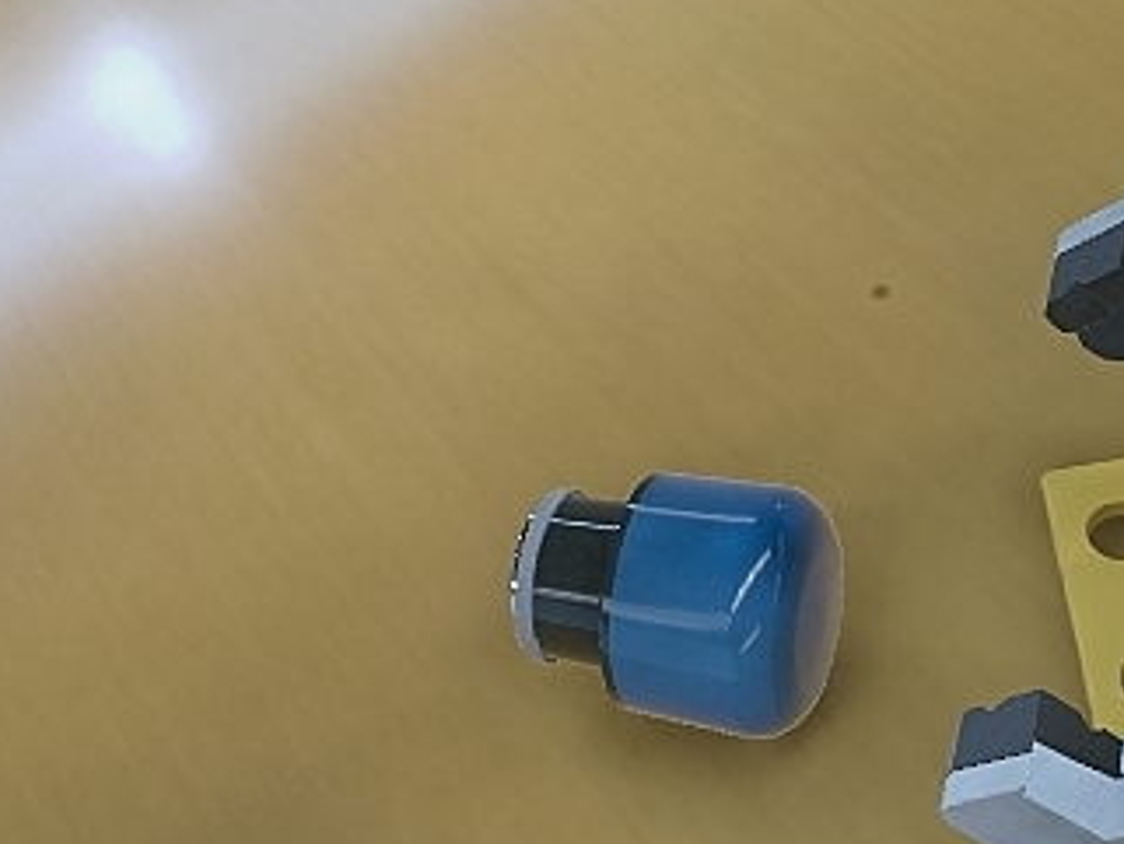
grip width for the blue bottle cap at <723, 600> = 0.056 metres.
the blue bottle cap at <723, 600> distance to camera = 0.340 metres.
